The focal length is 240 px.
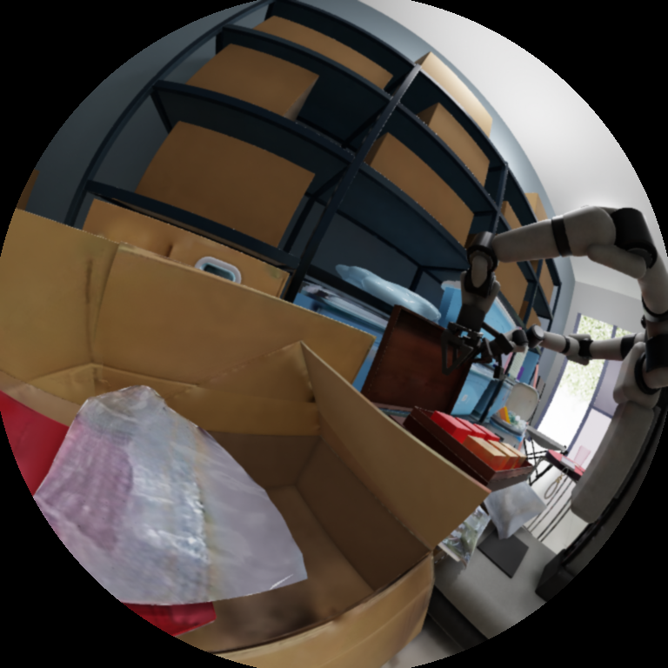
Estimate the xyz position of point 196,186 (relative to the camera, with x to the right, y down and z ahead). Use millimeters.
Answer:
(-328, -351, 418)

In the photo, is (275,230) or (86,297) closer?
(86,297)

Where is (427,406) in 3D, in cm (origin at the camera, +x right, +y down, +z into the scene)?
(31.1, 24.1, 71.8)

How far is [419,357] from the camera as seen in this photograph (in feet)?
2.142

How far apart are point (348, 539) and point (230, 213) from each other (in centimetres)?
86.1

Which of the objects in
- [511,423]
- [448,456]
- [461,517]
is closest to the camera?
[461,517]

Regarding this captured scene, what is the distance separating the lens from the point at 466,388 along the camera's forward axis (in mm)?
997

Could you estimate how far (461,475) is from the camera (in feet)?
0.604

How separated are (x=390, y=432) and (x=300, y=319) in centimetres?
27.3

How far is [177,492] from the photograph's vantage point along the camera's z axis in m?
0.186

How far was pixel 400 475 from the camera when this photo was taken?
11.25 inches

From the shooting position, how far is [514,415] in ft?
3.429

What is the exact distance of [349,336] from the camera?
1.753 feet

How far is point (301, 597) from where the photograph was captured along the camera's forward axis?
0.274 metres

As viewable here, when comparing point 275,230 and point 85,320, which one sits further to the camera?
point 275,230

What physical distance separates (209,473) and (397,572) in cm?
46.9

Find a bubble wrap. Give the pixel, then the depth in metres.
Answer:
(111, 477), 0.138 metres

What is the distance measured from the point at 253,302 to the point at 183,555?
38.1 cm
